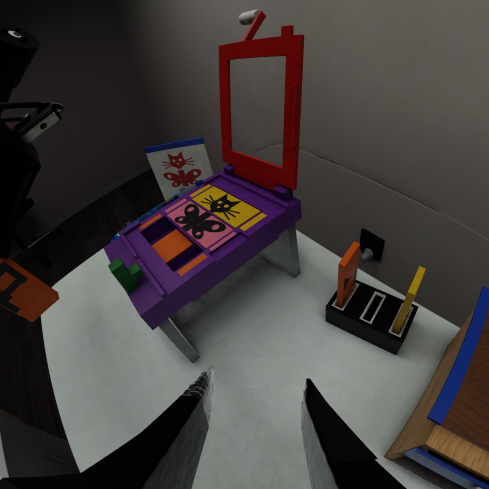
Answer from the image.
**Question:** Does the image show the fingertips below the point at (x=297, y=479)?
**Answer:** No.

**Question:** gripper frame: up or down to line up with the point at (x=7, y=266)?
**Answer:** It's up.

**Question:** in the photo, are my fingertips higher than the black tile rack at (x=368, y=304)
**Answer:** No.

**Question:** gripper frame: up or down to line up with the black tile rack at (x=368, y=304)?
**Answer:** Shift down.

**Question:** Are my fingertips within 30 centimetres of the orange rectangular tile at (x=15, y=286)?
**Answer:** Yes

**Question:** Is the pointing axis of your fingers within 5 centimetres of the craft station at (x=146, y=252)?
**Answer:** No

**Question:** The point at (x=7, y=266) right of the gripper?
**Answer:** No

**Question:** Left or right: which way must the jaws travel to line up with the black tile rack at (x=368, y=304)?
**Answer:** Going by the photo, right.

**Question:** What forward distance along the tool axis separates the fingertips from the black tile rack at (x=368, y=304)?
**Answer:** I'd say 0.179 metres.

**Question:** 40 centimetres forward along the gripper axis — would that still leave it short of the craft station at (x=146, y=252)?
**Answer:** No

